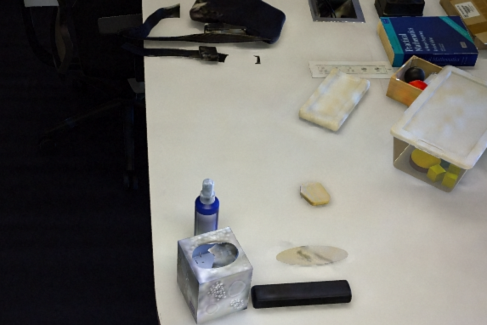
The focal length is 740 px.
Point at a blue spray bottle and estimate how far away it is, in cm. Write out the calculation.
Pixel: (204, 209)
Endpoints: (194, 207), (219, 208)
Apparent size = √((219 - 194)² + (208 - 207)²) = 25 px
True size ≈ 4.9 cm
Depth = focal length × true size / apparent size = 740 × 4.9 / 25 = 145.0 cm
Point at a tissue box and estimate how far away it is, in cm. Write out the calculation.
Pixel: (208, 294)
Endpoints: (201, 234), (227, 314)
Apparent size = √((227 - 201)² + (314 - 234)²) = 84 px
True size ≈ 16.9 cm
Depth = focal length × true size / apparent size = 740 × 16.9 / 84 = 148.9 cm
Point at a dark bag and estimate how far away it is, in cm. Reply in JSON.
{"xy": [218, 25], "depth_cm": 209.2}
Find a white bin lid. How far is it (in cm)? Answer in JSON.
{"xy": [447, 133], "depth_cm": 171.4}
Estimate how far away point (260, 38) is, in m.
2.086
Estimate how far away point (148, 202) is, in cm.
270.3
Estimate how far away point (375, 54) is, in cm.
211.2
